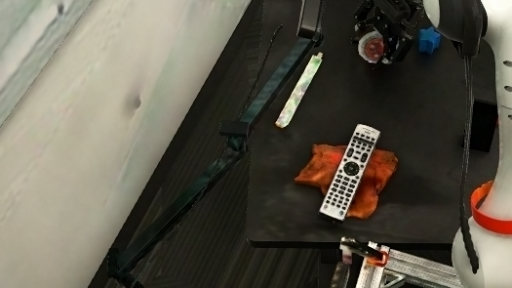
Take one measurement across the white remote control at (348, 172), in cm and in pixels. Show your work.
True size ≈ 5.0 cm
Edges: (337, 167), (362, 178)
Apparent size = √((362 - 337)² + (178 - 167)²) = 27 px
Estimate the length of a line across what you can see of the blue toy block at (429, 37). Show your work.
True size ≈ 5.1 cm
Edges: (429, 28), (429, 52)
Apparent size = 52 - 28 = 24 px
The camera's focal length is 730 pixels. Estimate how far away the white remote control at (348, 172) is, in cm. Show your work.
Distance = focal length × true size / apparent size = 730 × 5.0 / 27 = 135.2 cm
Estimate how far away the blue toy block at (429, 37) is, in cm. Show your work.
Distance = focal length × true size / apparent size = 730 × 5.1 / 24 = 155.1 cm
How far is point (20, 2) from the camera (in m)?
1.383
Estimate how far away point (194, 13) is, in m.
2.214
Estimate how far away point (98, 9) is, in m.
1.709
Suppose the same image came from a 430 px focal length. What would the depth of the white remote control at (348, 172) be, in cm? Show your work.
Distance = focal length × true size / apparent size = 430 × 5.0 / 27 = 79.6 cm
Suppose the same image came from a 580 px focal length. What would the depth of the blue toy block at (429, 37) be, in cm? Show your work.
Distance = focal length × true size / apparent size = 580 × 5.1 / 24 = 123.2 cm
